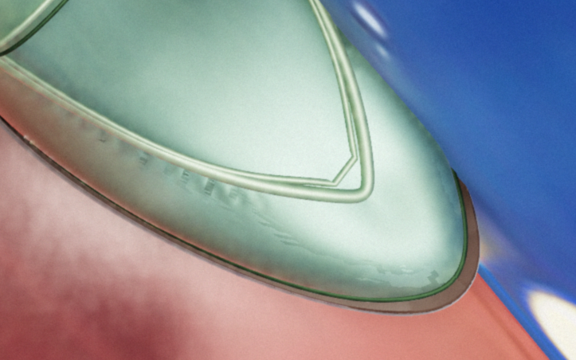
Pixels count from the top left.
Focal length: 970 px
Input: The point at (166, 166) from the green leather loafer at (183, 95), distance?
Output: 1.9cm
Input: Camera distance of the green leather loafer at (183, 95)?
Output: 23.9cm
Input: How much distance separates the camera from the point at (83, 330)?
Output: 28.2cm
Input: What is the distance between the camera and the point at (380, 298)?
Output: 26.5cm
